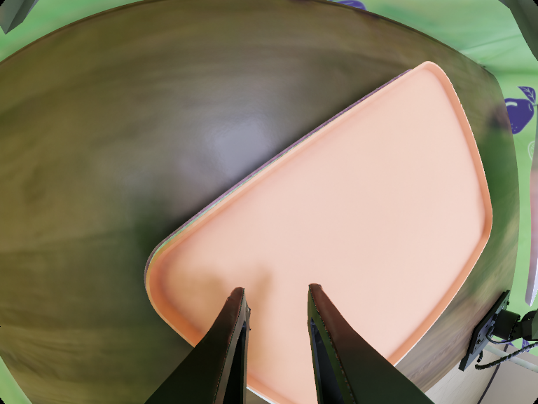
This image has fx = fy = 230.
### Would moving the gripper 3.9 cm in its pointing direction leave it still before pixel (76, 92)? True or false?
True

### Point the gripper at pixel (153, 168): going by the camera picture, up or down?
Up, in the camera frame.

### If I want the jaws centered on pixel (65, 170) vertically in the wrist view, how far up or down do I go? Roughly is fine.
4 cm up relative to the gripper axis.

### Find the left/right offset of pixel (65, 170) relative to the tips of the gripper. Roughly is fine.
16 cm left, more or less.

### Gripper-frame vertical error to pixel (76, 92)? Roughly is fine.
Jog 10 cm up.

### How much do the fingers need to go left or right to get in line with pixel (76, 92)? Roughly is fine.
Roughly 16 cm left.

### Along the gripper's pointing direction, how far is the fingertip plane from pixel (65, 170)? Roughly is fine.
Roughly 6 cm ahead of the tips.

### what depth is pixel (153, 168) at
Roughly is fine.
14 cm, roughly.

